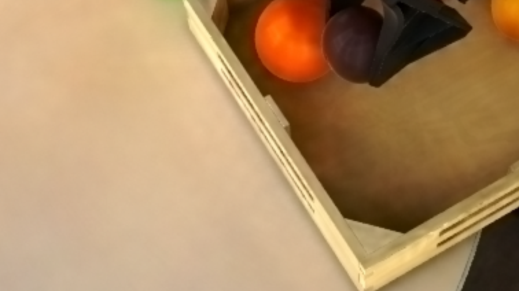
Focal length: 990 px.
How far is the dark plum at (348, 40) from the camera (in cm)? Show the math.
True size ~ 5.1 cm
Edge pixels: (340, 76), (358, 5)
Size in pixels = sqrt((358 - 340)**2 + (76 - 5)**2) = 73 px
Depth = focal length * true size / size in pixels = 990 * 5.1 / 73 = 69.2 cm
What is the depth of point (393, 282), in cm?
73.4
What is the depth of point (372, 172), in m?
0.78
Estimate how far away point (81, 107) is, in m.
0.84
